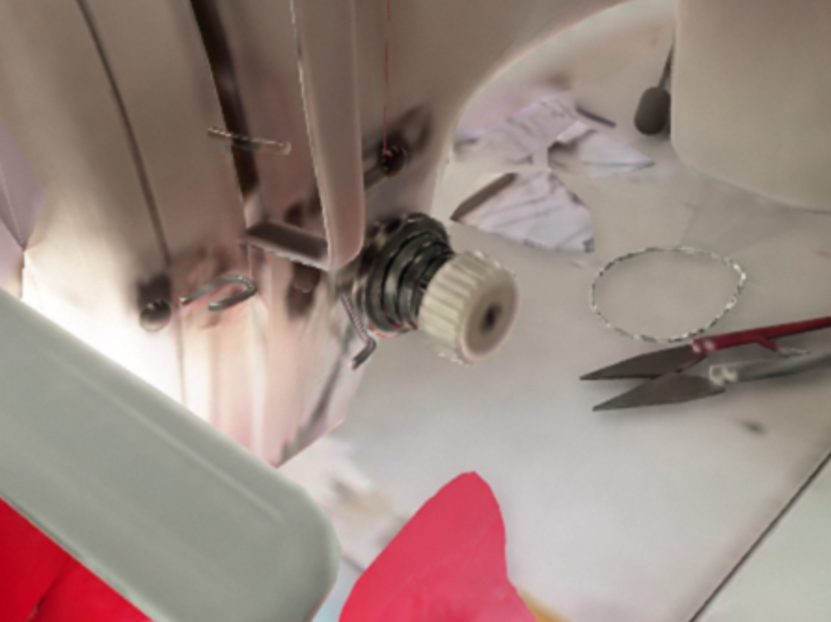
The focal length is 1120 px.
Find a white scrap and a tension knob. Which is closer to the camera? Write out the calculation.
White scrap: pixel (554, 222), depth: about 44.4 cm
Tension knob: pixel (449, 324), depth: about 20.8 cm
Comparison: 20.8 < 44.4
Answer: tension knob
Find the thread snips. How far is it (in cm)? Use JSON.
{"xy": [669, 384], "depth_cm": 36.3}
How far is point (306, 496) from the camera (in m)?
0.171
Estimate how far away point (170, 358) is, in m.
0.200
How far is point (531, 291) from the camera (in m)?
0.411
